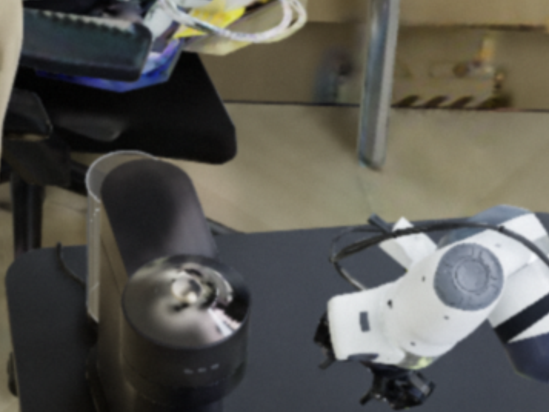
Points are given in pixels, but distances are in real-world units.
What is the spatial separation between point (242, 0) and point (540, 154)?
2.451 ft

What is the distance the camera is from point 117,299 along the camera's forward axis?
4.50 metres

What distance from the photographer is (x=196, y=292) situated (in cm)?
436.8

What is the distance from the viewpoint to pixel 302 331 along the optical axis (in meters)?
4.77

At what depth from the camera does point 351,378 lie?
15.475ft

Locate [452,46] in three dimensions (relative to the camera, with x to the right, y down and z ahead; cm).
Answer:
(26.2, -23.4, 601.3)

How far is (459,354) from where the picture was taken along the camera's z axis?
4.75 meters

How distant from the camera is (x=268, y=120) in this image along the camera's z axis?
607.4 cm

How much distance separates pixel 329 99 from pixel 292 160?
130 mm

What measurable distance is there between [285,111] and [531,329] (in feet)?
6.67

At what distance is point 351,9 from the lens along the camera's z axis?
5.92 meters

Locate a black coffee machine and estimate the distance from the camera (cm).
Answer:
[148,288], 438.3 cm

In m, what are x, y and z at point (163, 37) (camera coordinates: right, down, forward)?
(-0.146, -0.222, 5.425)

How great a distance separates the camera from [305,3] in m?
5.52

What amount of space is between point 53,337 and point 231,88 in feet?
4.53
